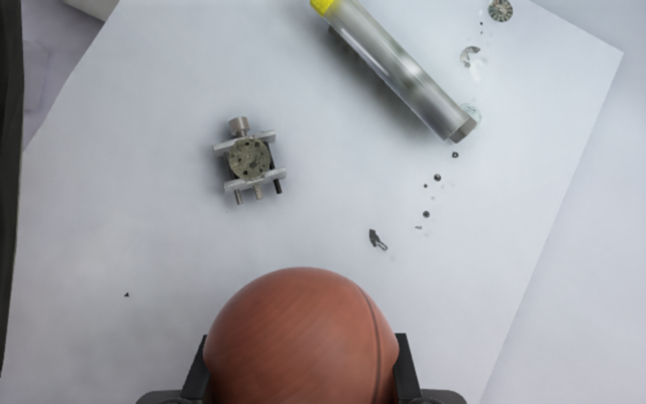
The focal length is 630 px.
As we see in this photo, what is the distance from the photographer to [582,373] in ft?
0.88

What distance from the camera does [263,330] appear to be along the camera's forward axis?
0.568 ft

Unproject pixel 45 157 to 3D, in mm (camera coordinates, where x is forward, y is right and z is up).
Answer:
(254, -112, 18)

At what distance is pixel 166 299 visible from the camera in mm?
250

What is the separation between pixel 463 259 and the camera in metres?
0.27

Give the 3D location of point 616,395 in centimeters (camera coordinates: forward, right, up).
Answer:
(26.9, 12.6, -8.3)

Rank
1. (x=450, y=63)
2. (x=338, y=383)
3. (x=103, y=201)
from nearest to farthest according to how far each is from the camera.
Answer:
(x=338, y=383), (x=103, y=201), (x=450, y=63)

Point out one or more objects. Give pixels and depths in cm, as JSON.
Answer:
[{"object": "watch movement holder", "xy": [249, 158], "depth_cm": 25.0}, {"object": "round disc", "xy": [498, 9], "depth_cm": 28.8}]

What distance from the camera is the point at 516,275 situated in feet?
0.88

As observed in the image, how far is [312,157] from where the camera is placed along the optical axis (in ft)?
0.88

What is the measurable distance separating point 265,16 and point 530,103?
12.5 centimetres

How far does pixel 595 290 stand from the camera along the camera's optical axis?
0.28 meters

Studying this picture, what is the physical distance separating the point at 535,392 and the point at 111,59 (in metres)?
0.23

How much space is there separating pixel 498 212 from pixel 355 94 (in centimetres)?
8.1

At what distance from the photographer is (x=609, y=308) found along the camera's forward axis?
0.28m

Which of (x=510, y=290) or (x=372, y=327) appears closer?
(x=372, y=327)

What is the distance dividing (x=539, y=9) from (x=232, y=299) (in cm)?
20.2
